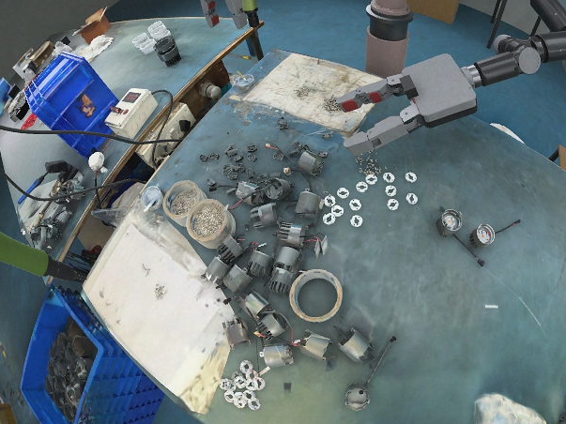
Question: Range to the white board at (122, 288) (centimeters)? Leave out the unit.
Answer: 57.4

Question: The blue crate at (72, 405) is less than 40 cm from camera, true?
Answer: no

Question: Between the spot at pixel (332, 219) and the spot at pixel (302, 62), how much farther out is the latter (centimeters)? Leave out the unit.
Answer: 22.5

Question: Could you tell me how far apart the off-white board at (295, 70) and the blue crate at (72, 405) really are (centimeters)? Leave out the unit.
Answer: 158.7

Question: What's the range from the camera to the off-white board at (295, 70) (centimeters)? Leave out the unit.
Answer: 76.8

